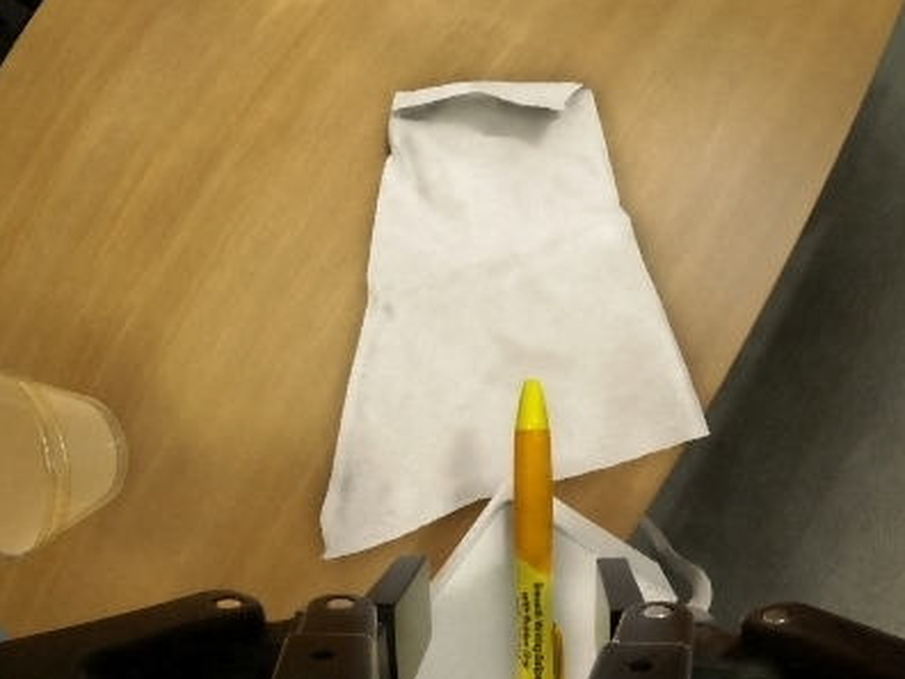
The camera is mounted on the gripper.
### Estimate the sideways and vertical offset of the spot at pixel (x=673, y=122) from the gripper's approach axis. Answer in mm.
Move 69 millimeters right and 169 millimeters up.

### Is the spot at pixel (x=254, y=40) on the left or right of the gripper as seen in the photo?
Should be left.

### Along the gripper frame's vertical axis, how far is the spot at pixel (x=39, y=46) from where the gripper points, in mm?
It's 242 millimeters up.

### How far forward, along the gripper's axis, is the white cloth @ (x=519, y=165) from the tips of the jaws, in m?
Estimated 0.145 meters.

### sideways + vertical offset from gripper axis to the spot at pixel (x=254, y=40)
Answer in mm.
Go 149 millimeters left and 222 millimeters up.

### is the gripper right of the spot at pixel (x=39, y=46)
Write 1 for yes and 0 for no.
1

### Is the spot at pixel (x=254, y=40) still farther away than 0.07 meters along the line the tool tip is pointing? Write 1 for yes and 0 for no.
1

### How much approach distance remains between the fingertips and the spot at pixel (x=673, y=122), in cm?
Looks like 15.1 centimeters.

